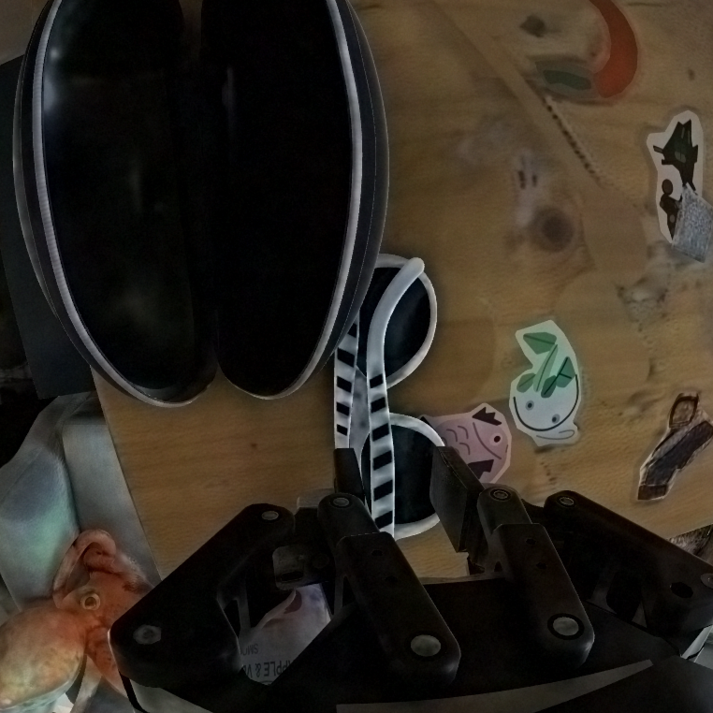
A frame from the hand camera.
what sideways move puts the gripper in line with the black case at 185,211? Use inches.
Left by 3.0 inches

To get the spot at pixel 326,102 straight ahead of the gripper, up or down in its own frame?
Up

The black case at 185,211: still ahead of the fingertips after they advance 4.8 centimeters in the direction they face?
No

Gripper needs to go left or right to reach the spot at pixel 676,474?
Right

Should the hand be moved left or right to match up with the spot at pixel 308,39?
Left

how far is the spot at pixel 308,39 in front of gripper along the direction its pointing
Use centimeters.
1.2 centimeters

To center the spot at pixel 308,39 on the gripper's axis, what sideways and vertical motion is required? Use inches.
Left by 1.2 inches and up by 6.1 inches

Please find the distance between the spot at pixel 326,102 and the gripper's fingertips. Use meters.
0.132 meters

